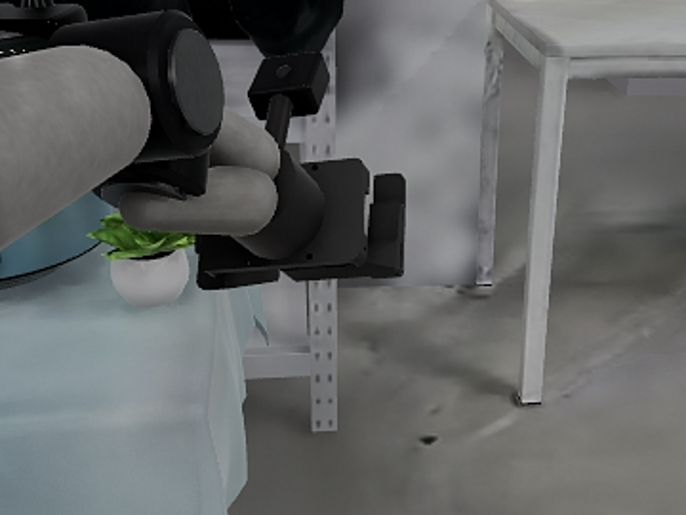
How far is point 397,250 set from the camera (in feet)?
1.795

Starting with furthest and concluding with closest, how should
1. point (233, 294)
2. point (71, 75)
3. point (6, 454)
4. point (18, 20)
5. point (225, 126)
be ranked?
point (233, 294) > point (18, 20) > point (6, 454) > point (225, 126) > point (71, 75)

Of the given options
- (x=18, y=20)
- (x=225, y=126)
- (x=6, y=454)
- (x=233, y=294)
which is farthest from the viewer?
(x=233, y=294)

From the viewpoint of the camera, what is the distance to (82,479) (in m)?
0.729

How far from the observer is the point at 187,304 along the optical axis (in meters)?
0.882

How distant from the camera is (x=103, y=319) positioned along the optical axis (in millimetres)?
856

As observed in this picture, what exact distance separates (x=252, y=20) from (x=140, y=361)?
754mm

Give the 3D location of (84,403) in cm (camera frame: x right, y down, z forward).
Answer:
(-19.8, 11.2, 73.1)

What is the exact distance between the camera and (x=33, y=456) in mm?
716

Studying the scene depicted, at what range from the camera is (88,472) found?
0.727 meters

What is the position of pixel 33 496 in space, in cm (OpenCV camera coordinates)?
(-23.5, 18.3, 72.8)

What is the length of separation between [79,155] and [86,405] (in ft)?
1.428

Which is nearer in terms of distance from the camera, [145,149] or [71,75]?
[71,75]

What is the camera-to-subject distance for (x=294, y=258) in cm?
54.5

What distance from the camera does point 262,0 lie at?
137.8 centimetres

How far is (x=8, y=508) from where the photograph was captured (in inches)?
28.72

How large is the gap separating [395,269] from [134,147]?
0.209 metres

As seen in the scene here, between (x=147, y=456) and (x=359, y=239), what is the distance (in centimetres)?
30.2

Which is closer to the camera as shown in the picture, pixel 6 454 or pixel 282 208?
pixel 282 208

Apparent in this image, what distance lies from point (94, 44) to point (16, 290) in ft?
1.856

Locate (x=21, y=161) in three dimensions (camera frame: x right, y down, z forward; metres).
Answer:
(-0.100, -0.030, 0.301)

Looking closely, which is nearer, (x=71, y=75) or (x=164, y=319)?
(x=71, y=75)

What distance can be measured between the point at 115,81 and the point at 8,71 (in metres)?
0.048
